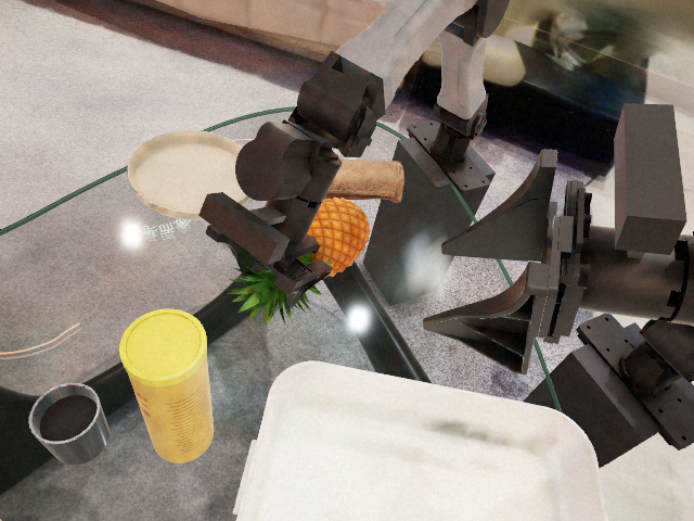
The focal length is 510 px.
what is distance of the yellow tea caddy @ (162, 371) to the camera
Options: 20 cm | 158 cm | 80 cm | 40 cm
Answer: 40 cm
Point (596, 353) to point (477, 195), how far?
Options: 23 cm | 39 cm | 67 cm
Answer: 39 cm
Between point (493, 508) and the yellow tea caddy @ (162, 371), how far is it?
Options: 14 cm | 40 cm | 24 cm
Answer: 40 cm
